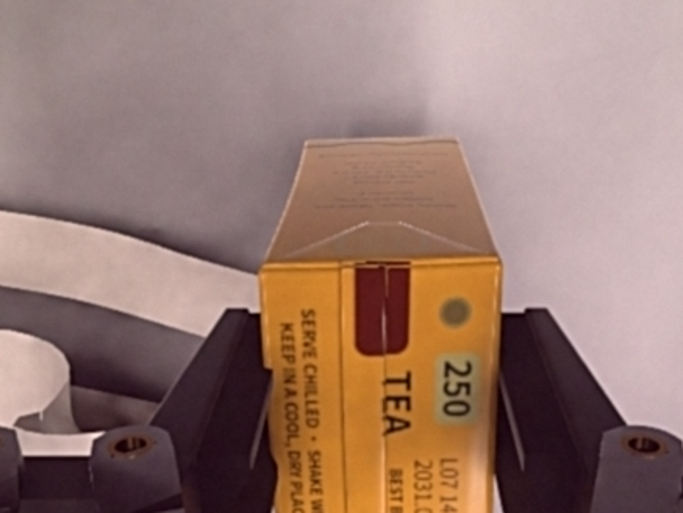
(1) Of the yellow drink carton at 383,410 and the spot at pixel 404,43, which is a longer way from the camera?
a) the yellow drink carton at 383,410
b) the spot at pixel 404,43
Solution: b
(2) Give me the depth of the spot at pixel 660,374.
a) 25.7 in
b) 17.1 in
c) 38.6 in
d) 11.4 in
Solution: d
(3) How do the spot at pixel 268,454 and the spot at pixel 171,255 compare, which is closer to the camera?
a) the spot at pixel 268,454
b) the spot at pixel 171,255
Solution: a
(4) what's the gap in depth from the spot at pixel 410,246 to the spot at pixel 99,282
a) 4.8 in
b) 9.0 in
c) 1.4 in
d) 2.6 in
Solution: a
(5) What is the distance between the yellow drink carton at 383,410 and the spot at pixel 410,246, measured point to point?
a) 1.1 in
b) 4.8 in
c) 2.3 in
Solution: a
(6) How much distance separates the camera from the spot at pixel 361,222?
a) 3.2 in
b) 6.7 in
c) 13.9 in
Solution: b
